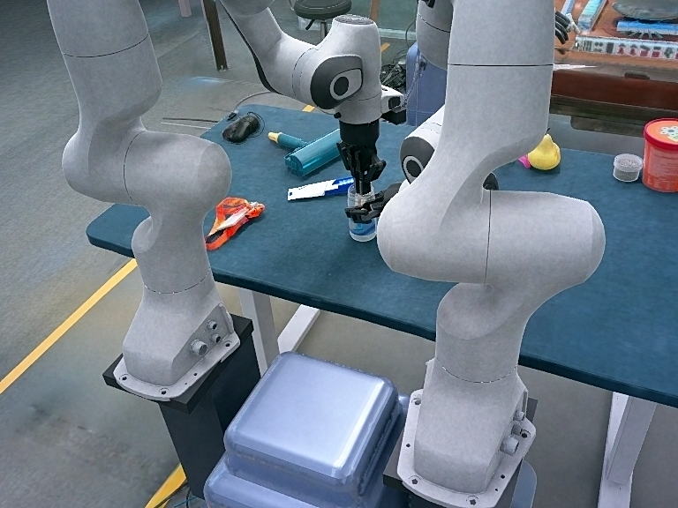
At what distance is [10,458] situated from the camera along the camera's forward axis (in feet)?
6.159

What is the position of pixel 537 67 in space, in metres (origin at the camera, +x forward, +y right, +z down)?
(0.643, 0.199, -0.187)

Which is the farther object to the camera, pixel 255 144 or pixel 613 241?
pixel 255 144

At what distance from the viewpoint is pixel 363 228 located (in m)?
1.316

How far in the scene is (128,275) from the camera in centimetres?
252.1

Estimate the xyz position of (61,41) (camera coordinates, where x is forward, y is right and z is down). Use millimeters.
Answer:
(770, -333, -256)

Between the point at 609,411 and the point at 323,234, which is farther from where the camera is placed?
the point at 609,411

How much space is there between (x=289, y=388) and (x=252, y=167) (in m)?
0.767

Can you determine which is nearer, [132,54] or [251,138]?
[132,54]

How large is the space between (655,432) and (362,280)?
1.097 m

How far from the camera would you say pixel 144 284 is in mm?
1029

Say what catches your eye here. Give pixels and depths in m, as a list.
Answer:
- orange lanyard (236,219): 1.388 m
- black computer mouse (243,129): 1.730 m

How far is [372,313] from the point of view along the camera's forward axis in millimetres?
1172

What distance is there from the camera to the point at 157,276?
3.246 feet

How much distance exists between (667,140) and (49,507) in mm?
1784

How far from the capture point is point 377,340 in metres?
2.147

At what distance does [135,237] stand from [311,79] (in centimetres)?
37.3

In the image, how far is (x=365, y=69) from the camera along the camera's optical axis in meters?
1.093
